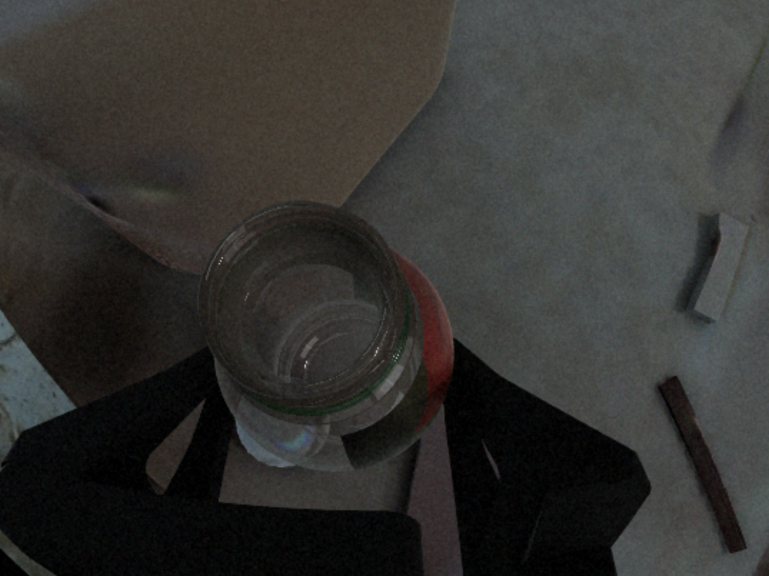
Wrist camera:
How far is it from the fingertips to the dark reddish-brown flat bar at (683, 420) (centimeters)? A rough figure will do. Write numbers in words.
=> Twenty-eight centimetres.
Would you say the white angular block is less than 60 centimetres from the gripper's fingertips? Answer yes or no.
=> Yes.
